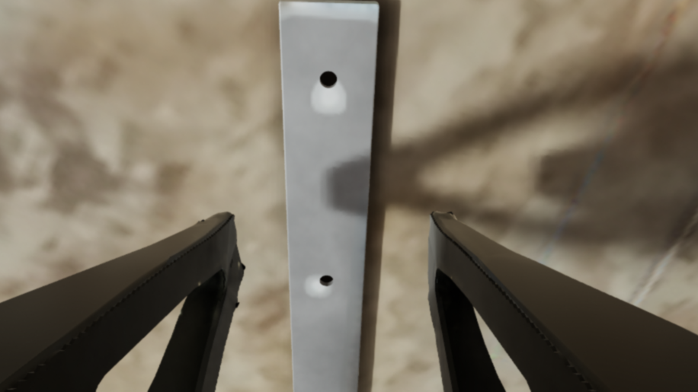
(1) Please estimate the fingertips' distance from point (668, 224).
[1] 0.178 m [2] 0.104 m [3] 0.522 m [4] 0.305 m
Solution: [2] 0.104 m
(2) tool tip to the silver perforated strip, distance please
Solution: 0.020 m
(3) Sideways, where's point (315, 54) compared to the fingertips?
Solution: 0.004 m to the left
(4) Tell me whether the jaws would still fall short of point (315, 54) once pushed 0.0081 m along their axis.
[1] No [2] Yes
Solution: [2] Yes
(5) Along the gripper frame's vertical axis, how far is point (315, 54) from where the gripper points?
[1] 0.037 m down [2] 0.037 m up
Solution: [2] 0.037 m up
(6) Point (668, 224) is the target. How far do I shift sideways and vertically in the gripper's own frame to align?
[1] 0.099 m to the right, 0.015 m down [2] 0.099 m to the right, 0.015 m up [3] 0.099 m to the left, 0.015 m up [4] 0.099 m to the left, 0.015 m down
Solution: [1] 0.099 m to the right, 0.015 m down
